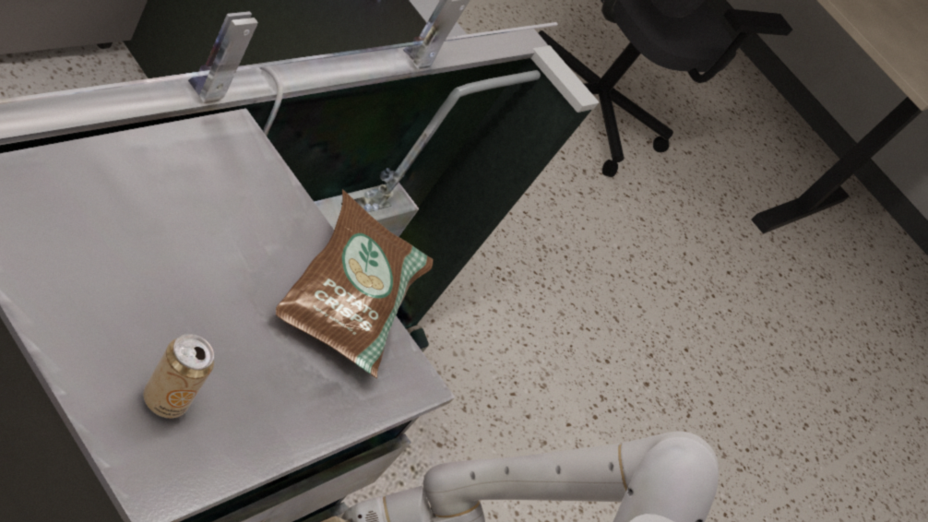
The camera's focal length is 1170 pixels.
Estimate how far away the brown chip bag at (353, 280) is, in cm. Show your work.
Real size ≈ 15.4 cm
Opposite edges: (314, 258), (399, 306)
Size in the image = √((399 - 314)² + (306 - 258)²) = 98 px
Depth = focal length · real size / size in the image = 1170 · 15.4 / 98 = 183.9 cm
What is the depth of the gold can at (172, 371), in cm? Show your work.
Real size ≈ 6.6 cm
Opposite edges: (157, 363), (200, 388)
Size in the image = √((200 - 157)² + (388 - 363)²) = 50 px
Depth = focal length · real size / size in the image = 1170 · 6.6 / 50 = 154.4 cm
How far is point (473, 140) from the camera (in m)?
2.74
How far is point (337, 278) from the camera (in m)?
1.79
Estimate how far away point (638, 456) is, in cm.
173.3
